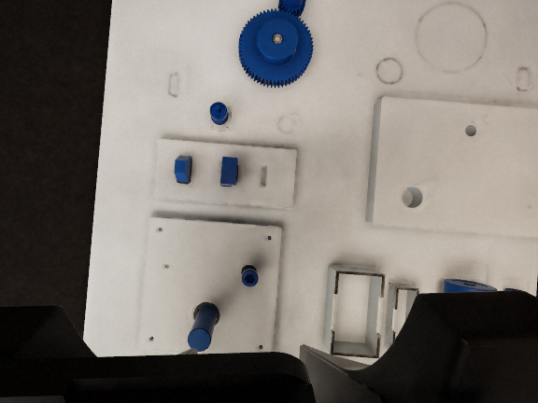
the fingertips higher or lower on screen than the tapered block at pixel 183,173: lower
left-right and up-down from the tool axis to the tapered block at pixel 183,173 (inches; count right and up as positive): (-1.9, 2.6)
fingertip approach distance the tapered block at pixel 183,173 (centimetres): 10.5
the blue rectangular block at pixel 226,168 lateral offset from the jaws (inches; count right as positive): -0.6
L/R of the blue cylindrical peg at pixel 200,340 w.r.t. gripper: left
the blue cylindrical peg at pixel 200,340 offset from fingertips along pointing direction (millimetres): 37
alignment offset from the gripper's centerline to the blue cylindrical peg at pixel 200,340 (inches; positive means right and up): (-1.2, -1.3)
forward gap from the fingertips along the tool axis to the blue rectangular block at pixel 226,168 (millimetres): 107
